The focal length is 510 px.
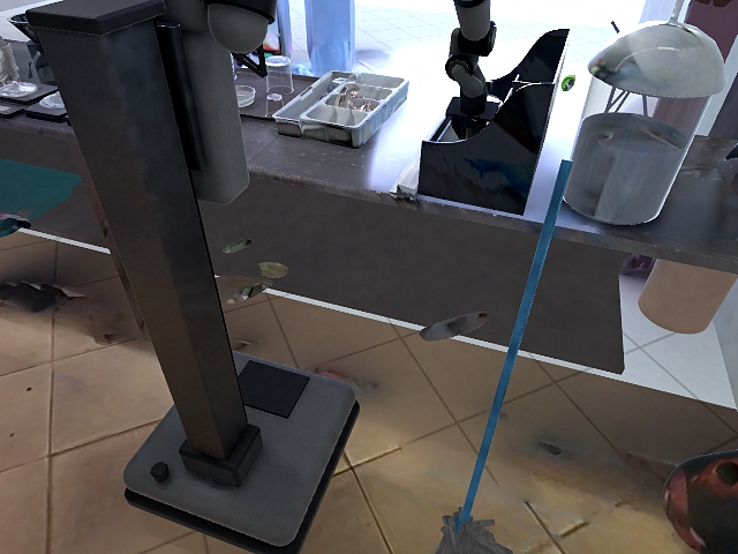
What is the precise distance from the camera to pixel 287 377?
147.9 cm

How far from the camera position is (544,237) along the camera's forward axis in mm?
986

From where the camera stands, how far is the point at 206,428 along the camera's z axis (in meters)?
1.120

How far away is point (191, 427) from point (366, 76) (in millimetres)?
1096

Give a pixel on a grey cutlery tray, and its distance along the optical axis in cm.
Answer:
(305,106), 144.2 cm

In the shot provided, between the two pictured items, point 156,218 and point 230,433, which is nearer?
point 156,218

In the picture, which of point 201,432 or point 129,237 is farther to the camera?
point 201,432

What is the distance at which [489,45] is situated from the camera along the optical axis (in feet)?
3.112

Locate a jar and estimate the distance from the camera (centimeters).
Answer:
(629,157), 91.8 centimeters

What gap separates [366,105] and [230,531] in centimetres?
113.2

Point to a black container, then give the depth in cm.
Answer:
(521, 117), 91.9 cm

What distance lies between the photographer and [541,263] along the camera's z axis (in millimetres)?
1006

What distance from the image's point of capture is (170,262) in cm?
81.9

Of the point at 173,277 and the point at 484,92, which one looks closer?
the point at 173,277

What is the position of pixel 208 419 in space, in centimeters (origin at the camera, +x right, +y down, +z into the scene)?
(-34.6, 30.6, 109.2)

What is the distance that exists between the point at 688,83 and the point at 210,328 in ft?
3.068

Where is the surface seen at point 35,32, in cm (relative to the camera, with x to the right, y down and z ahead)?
(-98.2, -71.8, 149.6)

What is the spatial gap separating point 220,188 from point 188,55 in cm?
21.6

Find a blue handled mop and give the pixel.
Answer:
[467, 529]

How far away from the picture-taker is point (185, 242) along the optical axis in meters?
0.845

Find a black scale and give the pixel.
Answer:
[44,112]

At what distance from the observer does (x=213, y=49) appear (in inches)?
29.59
